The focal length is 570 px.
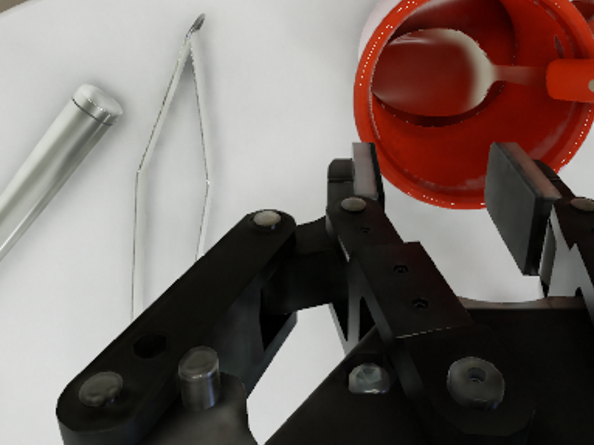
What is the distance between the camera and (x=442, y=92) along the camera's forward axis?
262 millimetres

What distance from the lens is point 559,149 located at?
0.695 feet

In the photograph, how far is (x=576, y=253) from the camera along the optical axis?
99 mm

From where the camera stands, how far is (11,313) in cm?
36.2

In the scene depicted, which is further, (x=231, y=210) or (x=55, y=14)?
(x=231, y=210)

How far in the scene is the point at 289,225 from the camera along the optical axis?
116mm

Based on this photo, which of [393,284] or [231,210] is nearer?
[393,284]

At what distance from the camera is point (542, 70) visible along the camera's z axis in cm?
20.5

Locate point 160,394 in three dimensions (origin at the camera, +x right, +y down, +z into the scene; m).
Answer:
(-0.018, 0.023, 0.082)

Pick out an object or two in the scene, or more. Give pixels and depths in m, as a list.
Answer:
- red spoon (436, 72): 0.260 m

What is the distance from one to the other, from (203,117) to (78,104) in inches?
2.34

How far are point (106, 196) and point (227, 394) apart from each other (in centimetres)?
25.3

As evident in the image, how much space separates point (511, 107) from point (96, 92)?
202 mm

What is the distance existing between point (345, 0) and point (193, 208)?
0.460ft

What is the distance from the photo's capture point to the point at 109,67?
0.930ft

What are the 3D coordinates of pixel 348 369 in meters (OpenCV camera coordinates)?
(0.008, 0.021, 0.088)

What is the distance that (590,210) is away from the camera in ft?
0.383
